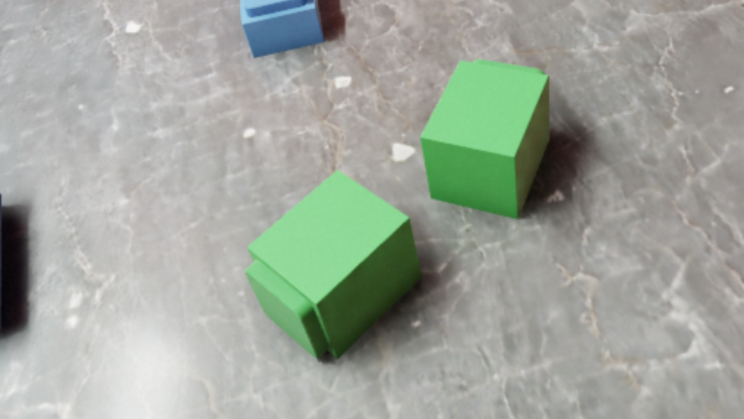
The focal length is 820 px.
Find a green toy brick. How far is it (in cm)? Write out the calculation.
Position in the image: (469, 161)
Edge pixels: (468, 207), (502, 63)
Size in the image = √((502 - 468)² + (207 - 63)²) = 148 px
Real size ≈ 5.1 cm
Depth = focal length · real size / size in the image = 820 · 5.1 / 148 = 28.3 cm
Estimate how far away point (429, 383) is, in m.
0.241
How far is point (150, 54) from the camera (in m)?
0.370
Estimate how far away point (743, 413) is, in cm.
22.0
